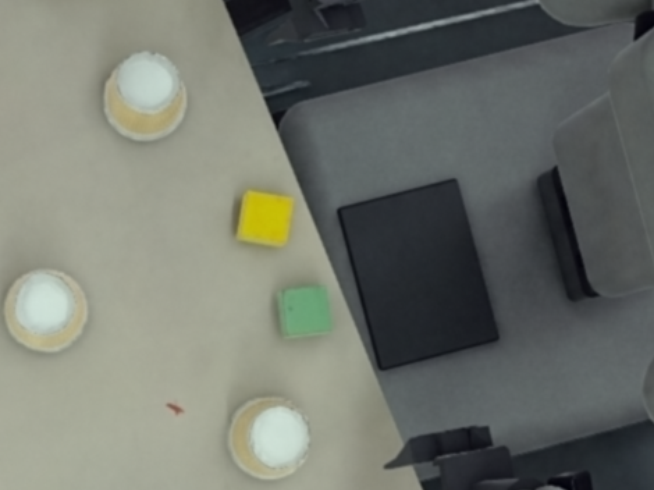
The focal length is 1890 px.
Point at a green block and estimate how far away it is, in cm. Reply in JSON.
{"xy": [309, 305], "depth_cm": 158.6}
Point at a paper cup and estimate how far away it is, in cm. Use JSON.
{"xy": [41, 325], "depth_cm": 152.9}
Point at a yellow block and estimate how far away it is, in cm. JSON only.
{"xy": [260, 220], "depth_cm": 158.6}
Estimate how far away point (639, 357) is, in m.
2.251
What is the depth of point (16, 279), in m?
1.606
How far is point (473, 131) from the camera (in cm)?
225.0
